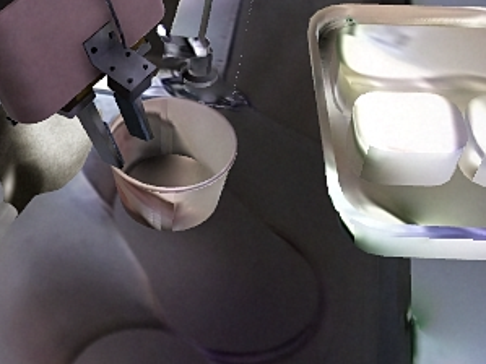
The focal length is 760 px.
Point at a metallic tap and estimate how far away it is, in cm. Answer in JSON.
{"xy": [197, 72], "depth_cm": 78.4}
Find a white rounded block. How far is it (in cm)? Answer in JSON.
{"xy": [436, 134], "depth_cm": 50.6}
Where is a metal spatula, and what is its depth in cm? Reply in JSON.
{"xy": [33, 161], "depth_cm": 69.1}
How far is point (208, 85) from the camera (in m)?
0.791
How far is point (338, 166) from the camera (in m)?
0.532
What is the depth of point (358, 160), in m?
0.517
